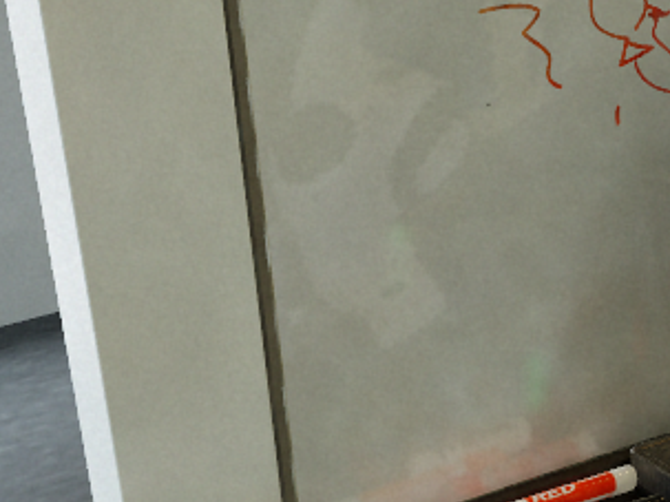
1. How long would a straight line from the surface at column 297, row 226 to the surface at column 549, row 54 be? (in m) Reply in plain English.
Straight-line distance, the surface at column 297, row 226 to the surface at column 549, row 54: 0.187m.
2. What's the range from the camera to the surface at column 317, row 390? (in m) Use a full sentence.
The distance from the camera to the surface at column 317, row 390 comes out to 0.965m.
3. Guess how far the surface at column 286, row 91 is from the lens. (in m) Answer in a sentence.
In camera coordinates, the surface at column 286, row 91 has a depth of 0.887m.
4. What's the as-the-crow-flies distance from the surface at column 385, row 169 to the surface at column 286, row 91? (in m) Answer in a sentence.
The 3D distance between the surface at column 385, row 169 and the surface at column 286, row 91 comes to 0.084m.
5. What is the distance between the surface at column 317, row 390 and the surface at column 615, row 301, measured point to point? (in m) Answer in a sentence.
The surface at column 317, row 390 and the surface at column 615, row 301 are 0.217m apart.
6. Give me the depth of the surface at column 540, row 443. (in m) Answer in a sentence.
Looking through the camera, the surface at column 540, row 443 is about 1.054m away.
